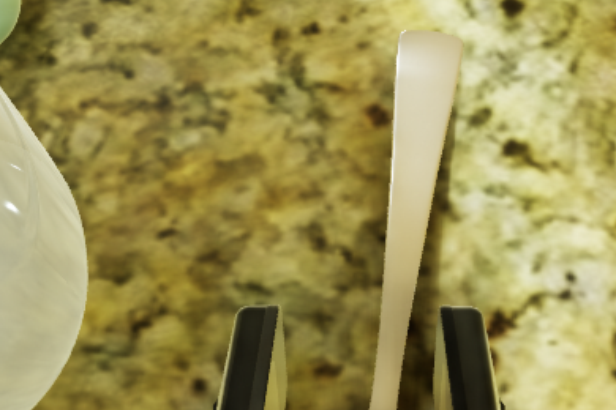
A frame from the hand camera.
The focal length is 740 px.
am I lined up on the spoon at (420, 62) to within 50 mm Yep.
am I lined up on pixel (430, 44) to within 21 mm Nope.
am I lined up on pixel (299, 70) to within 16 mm Nope.
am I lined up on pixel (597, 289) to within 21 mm Nope.
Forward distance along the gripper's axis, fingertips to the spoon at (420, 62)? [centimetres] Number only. 6.4
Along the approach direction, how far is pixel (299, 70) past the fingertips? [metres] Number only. 0.065
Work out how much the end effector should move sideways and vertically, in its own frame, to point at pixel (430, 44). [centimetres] right by 1.6, up by 3.2
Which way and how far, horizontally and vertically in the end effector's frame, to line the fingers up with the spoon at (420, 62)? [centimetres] right by 1.4, up by 2.9
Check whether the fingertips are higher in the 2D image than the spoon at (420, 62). Nope.
